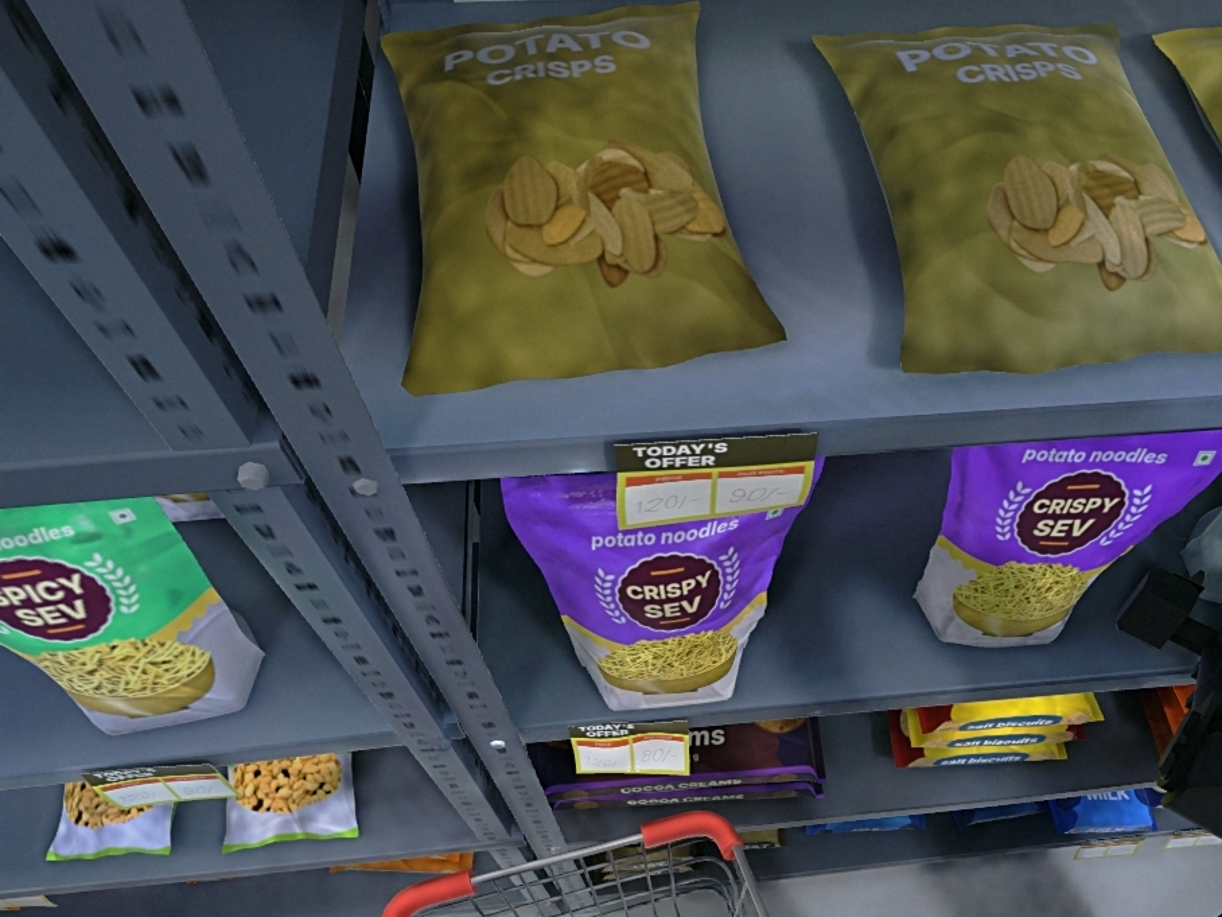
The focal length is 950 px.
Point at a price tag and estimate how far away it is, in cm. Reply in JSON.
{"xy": [673, 473], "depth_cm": 48.4}
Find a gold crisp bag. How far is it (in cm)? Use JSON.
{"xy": [1030, 197], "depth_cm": 49.2}
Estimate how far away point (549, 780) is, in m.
1.05
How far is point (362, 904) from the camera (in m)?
1.41
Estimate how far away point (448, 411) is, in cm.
47.4
